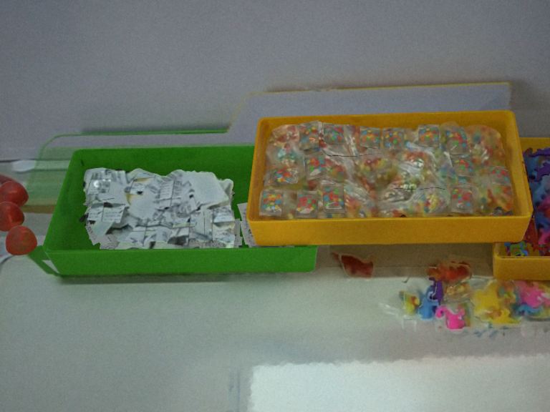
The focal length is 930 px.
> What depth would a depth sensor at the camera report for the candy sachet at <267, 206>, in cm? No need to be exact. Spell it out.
eighty-one centimetres
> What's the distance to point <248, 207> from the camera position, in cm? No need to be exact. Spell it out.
eighty-one centimetres
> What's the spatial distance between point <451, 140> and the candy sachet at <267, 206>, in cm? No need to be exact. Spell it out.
eighteen centimetres
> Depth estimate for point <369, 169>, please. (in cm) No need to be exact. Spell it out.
eighty-four centimetres
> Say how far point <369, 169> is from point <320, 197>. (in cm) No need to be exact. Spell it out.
five centimetres
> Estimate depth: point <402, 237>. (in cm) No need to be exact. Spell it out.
eighty centimetres
